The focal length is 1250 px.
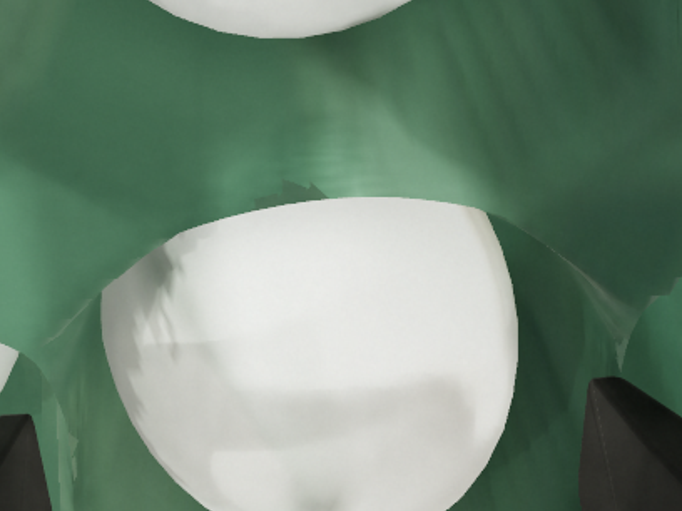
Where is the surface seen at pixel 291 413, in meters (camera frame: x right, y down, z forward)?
(-0.004, 0.014, 0.108)

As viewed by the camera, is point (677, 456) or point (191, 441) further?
point (191, 441)

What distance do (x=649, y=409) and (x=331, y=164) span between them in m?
0.033

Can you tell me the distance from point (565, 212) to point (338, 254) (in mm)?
20

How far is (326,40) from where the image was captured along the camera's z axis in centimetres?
11.6

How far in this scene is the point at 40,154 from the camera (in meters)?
0.094

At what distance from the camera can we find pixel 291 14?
0.324ft

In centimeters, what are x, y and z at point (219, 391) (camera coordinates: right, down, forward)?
(-1.1, 1.2, 11.1)

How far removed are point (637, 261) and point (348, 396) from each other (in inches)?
1.06

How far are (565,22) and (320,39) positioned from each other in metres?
0.024

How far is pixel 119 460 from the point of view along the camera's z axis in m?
0.128

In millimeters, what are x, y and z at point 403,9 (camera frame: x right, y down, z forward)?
(6, -23, 117)

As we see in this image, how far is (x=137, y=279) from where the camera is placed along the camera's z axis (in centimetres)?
11.9

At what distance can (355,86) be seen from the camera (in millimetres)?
112

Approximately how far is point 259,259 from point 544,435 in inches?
1.66

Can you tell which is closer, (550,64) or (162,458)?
(550,64)

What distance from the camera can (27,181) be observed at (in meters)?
0.094

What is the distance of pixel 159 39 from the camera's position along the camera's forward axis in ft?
0.363

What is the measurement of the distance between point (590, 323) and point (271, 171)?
1.55 inches

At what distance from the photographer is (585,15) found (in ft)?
0.330

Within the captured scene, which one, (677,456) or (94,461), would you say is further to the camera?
(94,461)
